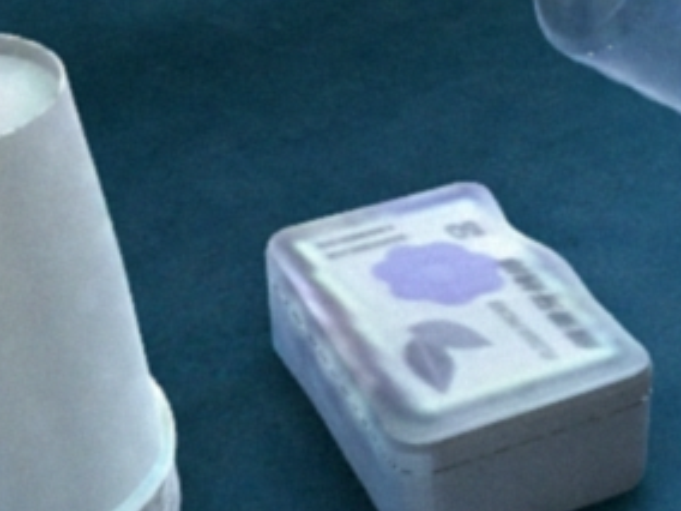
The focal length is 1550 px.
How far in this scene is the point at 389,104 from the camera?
0.48 m

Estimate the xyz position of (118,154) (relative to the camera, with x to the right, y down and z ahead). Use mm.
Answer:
(-66, -30, 464)

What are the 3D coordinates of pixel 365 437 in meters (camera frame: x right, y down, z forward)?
(0.005, 0.037, 0.315)

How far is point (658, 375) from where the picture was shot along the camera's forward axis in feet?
1.17

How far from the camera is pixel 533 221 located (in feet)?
1.36

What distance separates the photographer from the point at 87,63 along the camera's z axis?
51.8 cm

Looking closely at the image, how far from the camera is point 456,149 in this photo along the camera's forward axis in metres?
0.45

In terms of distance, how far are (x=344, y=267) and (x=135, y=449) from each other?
2.71 inches

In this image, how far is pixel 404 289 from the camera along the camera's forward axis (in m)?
0.34

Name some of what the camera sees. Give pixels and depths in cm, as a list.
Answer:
- small box (502, 368): 31.0 cm

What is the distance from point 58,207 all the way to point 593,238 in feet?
0.57

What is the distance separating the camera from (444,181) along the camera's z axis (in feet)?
1.43

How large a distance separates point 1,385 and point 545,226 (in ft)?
0.59

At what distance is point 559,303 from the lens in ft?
1.08

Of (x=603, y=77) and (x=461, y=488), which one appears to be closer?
(x=461, y=488)

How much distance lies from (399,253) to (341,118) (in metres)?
0.13
